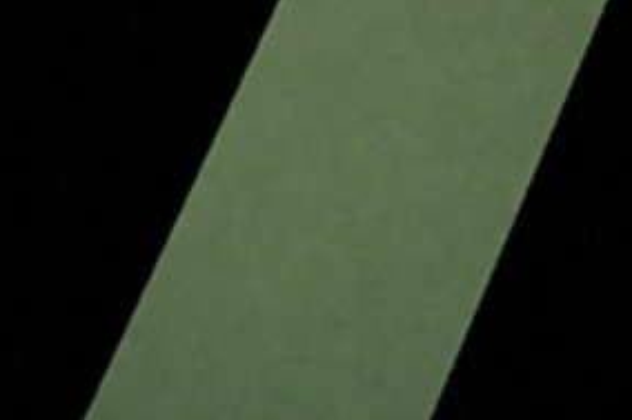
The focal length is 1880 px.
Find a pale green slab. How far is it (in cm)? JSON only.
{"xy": [457, 12], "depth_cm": 33.8}
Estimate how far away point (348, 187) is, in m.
0.326
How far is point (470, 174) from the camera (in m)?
0.331
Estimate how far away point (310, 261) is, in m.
0.322
